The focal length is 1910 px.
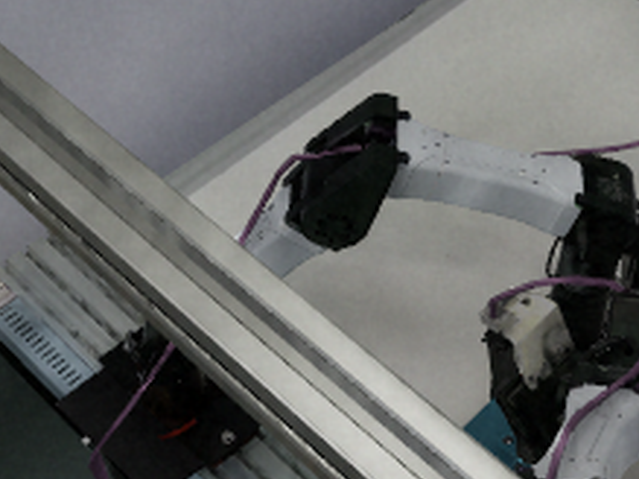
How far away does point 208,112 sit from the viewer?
2.290 meters

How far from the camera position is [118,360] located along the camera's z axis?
6.740 feet

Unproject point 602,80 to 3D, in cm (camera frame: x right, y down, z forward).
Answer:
(33.0, -18.6, 222.2)

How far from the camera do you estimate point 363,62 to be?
7.583 ft

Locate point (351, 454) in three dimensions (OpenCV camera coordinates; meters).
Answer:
(0.012, 0.079, 0.702)

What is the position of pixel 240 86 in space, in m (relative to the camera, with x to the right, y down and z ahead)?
(-0.095, -0.185, 2.303)

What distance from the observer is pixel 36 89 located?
0.866m

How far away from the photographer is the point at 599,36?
2271 mm

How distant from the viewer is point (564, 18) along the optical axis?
2.302m

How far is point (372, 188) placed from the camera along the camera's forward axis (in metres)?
1.703

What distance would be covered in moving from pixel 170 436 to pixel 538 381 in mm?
456

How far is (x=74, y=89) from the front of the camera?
2130 mm

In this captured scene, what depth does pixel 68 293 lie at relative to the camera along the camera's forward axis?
2.160 m
